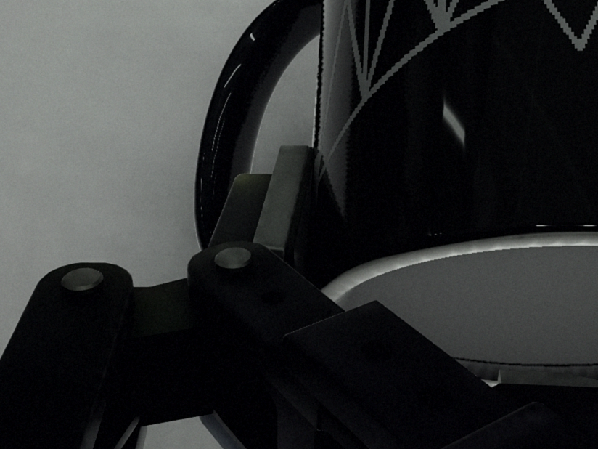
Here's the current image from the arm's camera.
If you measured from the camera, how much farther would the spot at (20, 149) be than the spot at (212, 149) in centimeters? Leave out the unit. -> 8.2
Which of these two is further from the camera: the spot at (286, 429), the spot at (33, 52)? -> spot at (33, 52)
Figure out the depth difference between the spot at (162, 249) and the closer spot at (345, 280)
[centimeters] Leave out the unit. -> 14.6
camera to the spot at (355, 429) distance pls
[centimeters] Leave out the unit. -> 8.9
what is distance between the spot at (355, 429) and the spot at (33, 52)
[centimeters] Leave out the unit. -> 22.8
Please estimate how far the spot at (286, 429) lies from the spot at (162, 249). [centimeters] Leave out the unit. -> 17.7
